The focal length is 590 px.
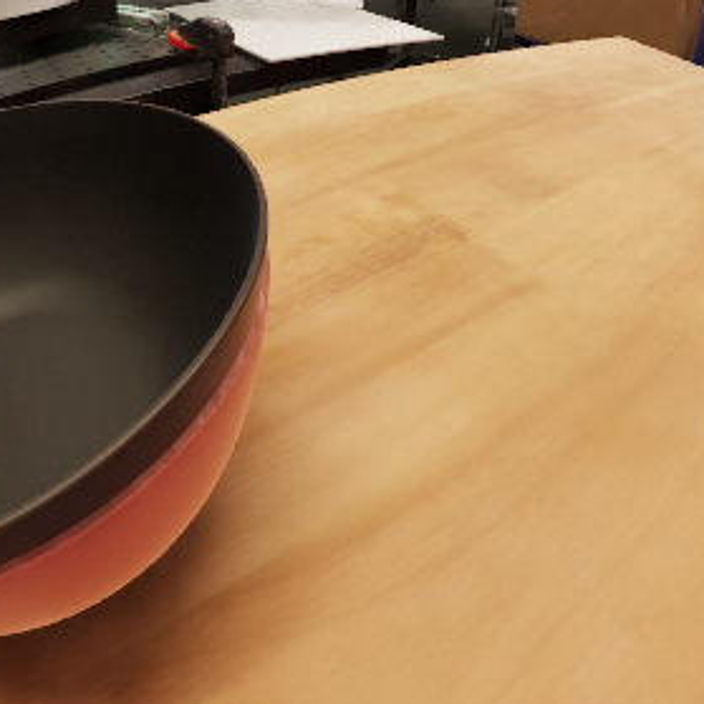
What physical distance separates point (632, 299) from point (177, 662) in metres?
0.231

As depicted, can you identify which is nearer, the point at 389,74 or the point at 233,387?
the point at 233,387

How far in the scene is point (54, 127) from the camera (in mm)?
181

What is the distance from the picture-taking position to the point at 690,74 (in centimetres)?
55.6

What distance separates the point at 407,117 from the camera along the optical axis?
390 mm

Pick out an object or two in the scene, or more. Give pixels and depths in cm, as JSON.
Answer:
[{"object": "light red bowl", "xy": [150, 513], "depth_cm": 10.1}]

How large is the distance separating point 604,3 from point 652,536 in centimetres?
157.9

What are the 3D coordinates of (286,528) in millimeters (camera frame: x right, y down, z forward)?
(-20, 52, 169)

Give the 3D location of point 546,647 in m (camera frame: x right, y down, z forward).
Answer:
(0.050, 0.081, 0.141)

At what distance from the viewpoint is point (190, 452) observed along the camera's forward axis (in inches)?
4.06

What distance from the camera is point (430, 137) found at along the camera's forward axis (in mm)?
366

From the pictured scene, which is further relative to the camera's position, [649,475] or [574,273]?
[574,273]

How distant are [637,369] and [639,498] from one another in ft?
0.204

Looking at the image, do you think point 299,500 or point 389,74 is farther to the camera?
point 389,74

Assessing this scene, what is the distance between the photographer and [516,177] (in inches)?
12.96

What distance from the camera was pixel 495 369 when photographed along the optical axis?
8.54 inches

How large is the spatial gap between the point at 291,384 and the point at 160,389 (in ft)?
0.172

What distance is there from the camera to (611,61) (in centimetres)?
55.3
